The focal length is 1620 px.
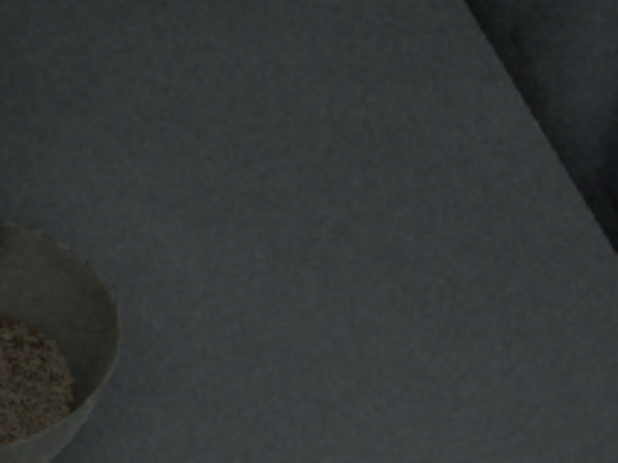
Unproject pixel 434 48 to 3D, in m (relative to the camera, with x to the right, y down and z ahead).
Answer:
(0.072, -0.104, 0.943)

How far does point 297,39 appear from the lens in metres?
0.939

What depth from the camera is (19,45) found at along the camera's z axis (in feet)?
2.994

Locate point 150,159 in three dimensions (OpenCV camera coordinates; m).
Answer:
(-0.082, -0.037, 0.839)

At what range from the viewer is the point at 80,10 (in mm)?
946

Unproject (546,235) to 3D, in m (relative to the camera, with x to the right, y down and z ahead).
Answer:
(0.117, 0.002, 0.817)

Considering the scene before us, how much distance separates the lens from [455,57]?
93.8 cm

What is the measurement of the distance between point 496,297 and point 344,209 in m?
0.093

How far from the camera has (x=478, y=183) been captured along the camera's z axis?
846mm

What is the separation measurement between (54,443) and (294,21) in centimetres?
47.2

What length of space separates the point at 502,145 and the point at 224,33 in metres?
0.178

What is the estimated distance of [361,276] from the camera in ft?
2.561

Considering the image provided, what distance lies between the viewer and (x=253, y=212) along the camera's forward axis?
81.2 cm

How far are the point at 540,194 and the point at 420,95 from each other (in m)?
0.101

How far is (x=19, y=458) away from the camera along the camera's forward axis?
1.701 feet

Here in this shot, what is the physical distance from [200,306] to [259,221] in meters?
0.071

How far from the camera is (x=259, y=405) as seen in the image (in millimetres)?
707

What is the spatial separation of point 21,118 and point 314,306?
0.677 feet
